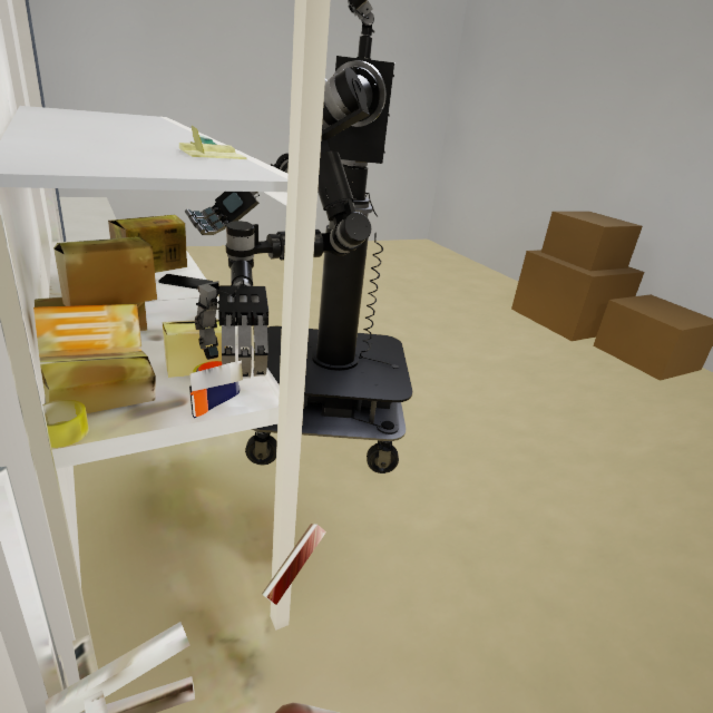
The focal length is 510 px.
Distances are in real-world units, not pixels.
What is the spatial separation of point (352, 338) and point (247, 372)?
37.03 inches

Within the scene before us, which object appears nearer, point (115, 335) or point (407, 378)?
point (115, 335)

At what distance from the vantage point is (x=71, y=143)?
1.074 metres

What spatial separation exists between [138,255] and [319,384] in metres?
0.818

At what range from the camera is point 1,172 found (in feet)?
2.399

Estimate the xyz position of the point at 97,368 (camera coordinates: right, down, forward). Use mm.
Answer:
(-533, 24, 1044)

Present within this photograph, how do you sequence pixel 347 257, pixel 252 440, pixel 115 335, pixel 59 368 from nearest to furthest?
pixel 59 368
pixel 115 335
pixel 347 257
pixel 252 440

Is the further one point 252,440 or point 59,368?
point 252,440

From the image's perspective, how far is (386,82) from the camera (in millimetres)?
1498

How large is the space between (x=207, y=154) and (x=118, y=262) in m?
0.358

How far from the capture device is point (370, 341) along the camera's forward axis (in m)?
2.262

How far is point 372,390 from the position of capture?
1884 mm

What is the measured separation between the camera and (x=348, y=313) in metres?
1.907

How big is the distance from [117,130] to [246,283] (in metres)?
0.649

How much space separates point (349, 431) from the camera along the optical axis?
1.934m

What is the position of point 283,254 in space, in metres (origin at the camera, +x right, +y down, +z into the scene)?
(-0.184, -0.257, 1.282)

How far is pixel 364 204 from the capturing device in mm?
1752
